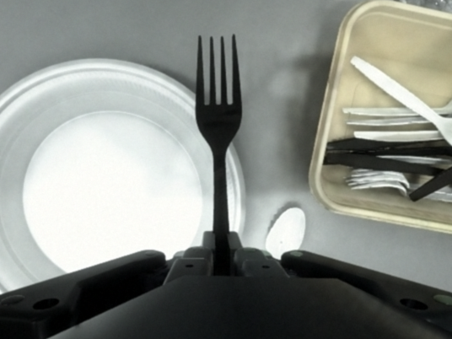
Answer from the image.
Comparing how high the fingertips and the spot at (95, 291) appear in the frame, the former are higher.
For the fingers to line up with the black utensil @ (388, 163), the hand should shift 0.142 metres to the right.
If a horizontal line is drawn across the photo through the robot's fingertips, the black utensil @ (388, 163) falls above it.
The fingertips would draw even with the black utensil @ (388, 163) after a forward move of 0.077 metres.
